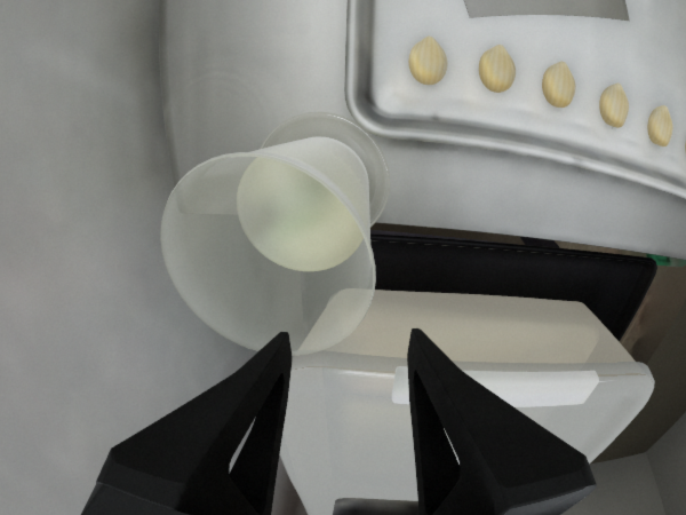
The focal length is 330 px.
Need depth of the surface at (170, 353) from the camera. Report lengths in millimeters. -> It's 360 mm away.
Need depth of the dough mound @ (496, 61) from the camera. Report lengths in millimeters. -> It's 185 mm away.
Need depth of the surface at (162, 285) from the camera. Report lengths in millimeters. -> It's 341 mm away.
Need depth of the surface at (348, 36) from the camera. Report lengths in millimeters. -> It's 185 mm away.
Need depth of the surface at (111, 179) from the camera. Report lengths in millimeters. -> It's 242 mm away.
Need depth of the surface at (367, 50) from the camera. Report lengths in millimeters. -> It's 206 mm away.
